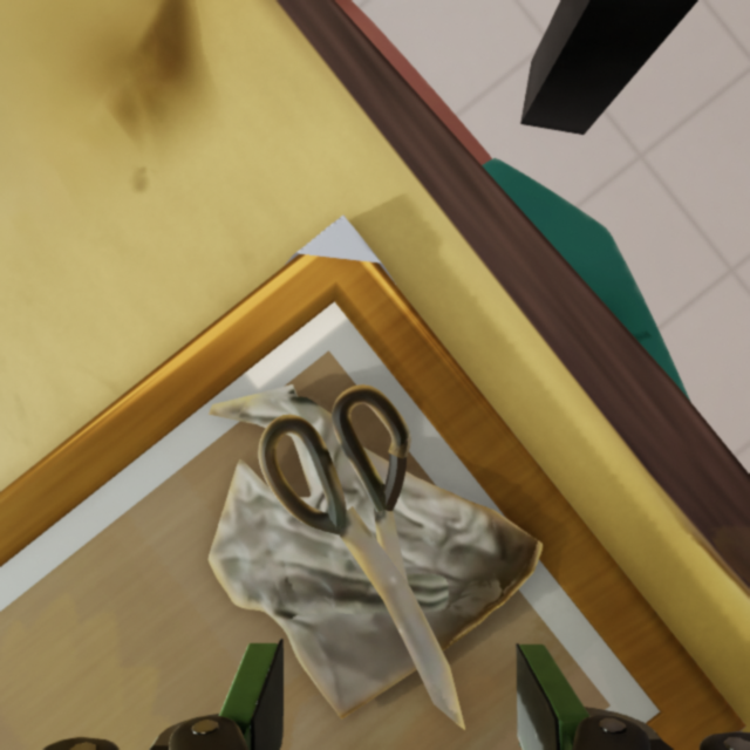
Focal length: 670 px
Query: In the left-right direction, how far is the scissors at x=382, y=560 from the fingers in centimeters?
Result: The side offset from the fingertips to the scissors at x=382, y=560 works out to 0.2 centimetres left.
Query: Please report the left/right offset of point x=346, y=308 from the gripper. (in centimeters)
Result: Compared with the fingertips, point x=346, y=308 sits off to the side by 2.1 centimetres left.
Query: Point x=231, y=327: lateral and vertical shift needed to align the TCP in centimeters?
Result: In the plane perpendicular to the gripper's axis, the tool must move to align with point x=231, y=327 by 8.3 centimetres left and 10.3 centimetres up.
